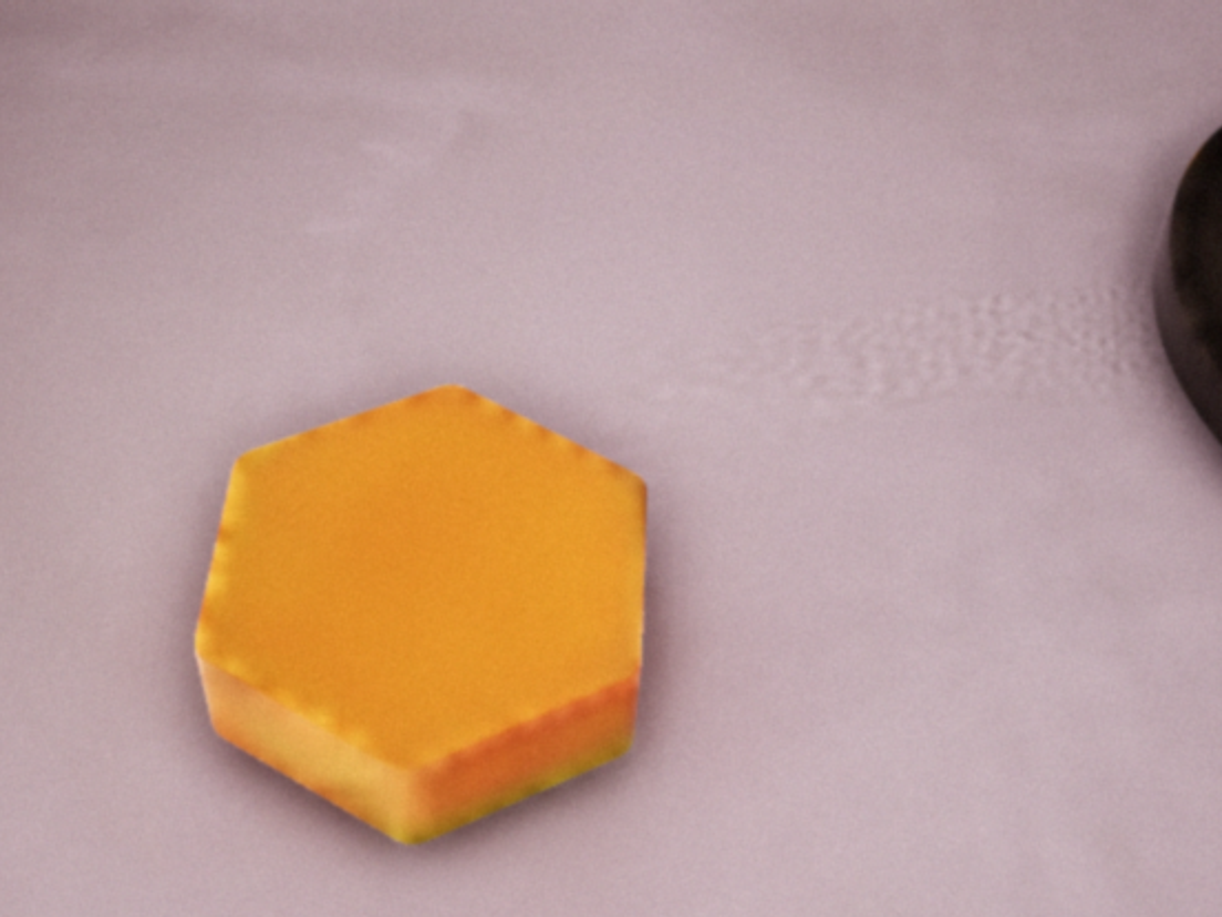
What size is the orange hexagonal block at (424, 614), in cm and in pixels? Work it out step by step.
True size ≈ 4.6 cm
Opposite edges: (201, 605), (641, 623)
Size in the image = √((641 − 201)² + (623 − 605)²) = 440 px
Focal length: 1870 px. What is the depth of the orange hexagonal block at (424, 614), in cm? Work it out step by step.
Distance = focal length × true size ÷ size in the image = 1870 × 4.6 ÷ 440 = 19.6 cm
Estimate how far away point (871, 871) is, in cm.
19.9
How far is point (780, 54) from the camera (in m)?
0.290
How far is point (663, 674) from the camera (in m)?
0.213
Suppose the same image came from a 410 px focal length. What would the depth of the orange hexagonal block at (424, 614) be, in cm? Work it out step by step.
Distance = focal length × true size ÷ size in the image = 410 × 4.6 ÷ 440 = 4.3 cm
